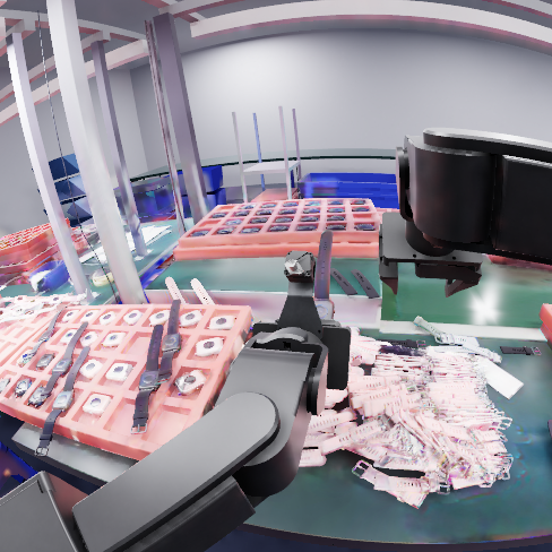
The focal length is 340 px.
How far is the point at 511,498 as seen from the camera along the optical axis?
0.931 ft

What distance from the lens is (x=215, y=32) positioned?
1039mm

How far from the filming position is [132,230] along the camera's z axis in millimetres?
1162

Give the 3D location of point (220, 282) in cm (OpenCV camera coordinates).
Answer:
(-11.9, 1.3, 70.7)

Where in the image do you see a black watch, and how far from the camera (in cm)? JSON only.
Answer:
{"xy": [167, 348], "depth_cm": 54.5}

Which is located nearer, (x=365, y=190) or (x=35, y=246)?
(x=35, y=246)

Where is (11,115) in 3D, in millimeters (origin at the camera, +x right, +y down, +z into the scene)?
(-1380, -944, 1288)

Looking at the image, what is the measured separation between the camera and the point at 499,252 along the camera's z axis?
19.3cm

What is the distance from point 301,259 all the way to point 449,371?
13.57 inches

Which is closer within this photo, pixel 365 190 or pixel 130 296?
pixel 130 296

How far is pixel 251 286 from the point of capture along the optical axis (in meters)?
0.673

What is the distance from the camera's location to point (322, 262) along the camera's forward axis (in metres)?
0.485

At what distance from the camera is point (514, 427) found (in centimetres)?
38.3

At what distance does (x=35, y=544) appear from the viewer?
0.373ft

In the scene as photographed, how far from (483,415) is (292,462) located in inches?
12.90

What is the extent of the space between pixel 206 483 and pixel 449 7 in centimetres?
143.9

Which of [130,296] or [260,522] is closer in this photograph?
[260,522]
